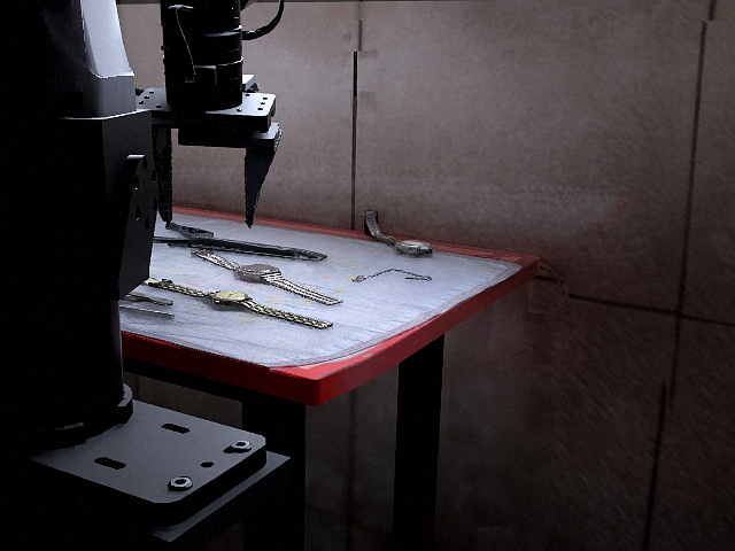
Tell me the distance from the viewpoint to pixel (x=79, y=319). Reply in plain English. -> Roughly 35.4 centimeters.
In this picture, how far from the camera is pixel (x=296, y=285)? Reply in plain English. -> Roughly 70.0 centimeters from the viewpoint.
Tell me the distance from the viewpoint to the silver wristwatch at (x=250, y=274). Reply in plain English. -> Close to 71.6 centimeters.
distance the silver wristwatch at (x=250, y=274) and the small gold tone wristwatch at (x=218, y=297)
Reply in plain English. -> The distance is about 8.0 centimeters.
camera distance: pixel (x=89, y=489) less than the small gold tone wristwatch at (x=218, y=297)? Return a boolean. -> True
How far does the camera sit from pixel (x=136, y=125)? Reply in plain English. -> 38.1 centimeters or so.
